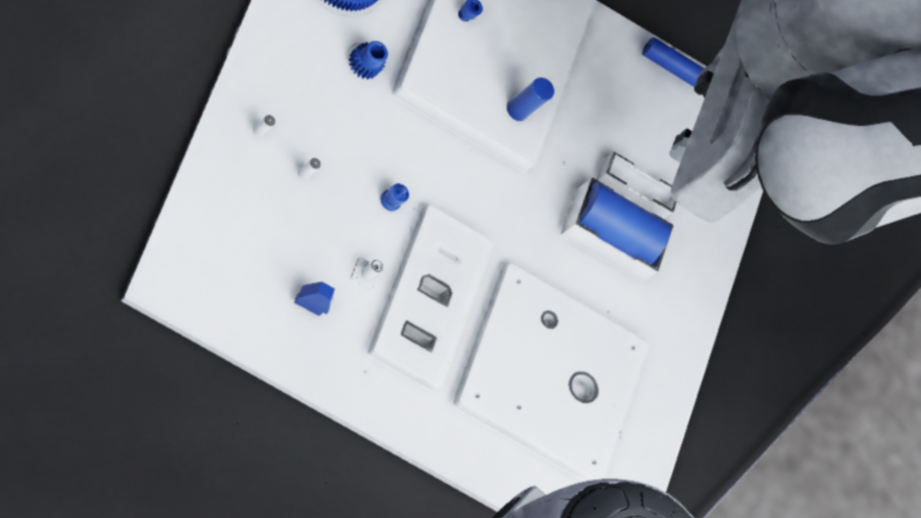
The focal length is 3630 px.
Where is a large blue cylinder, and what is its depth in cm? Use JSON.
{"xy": [599, 211], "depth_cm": 239.0}
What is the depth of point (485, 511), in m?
2.311
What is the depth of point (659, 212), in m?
2.445
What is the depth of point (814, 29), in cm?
221.6
